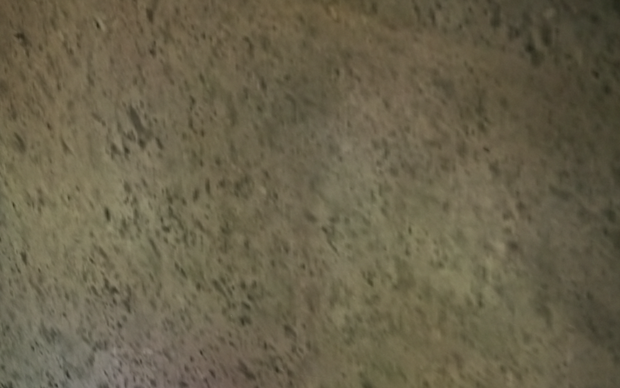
**From this vantage point, how far off is the surface at <211, 272>? Tell me briefly.**
The surface at <211, 272> lies at roughly 88.6 centimetres from the camera.

**From this vantage point, how far off is the surface at <416, 96>? Tell me briefly.**
The surface at <416, 96> lies at roughly 74.7 centimetres from the camera.

**From this vantage point, how far off is the surface at <170, 75>? Tell me briefly.**
The surface at <170, 75> lies at roughly 87.0 centimetres from the camera.

**From this vantage point, how far off is the surface at <209, 106>? Tell me briefly.**
The surface at <209, 106> lies at roughly 85.3 centimetres from the camera.

**From this vantage point, how far off is the surface at <5, 344>? Tell me briefly.**
The surface at <5, 344> lies at roughly 105.6 centimetres from the camera.

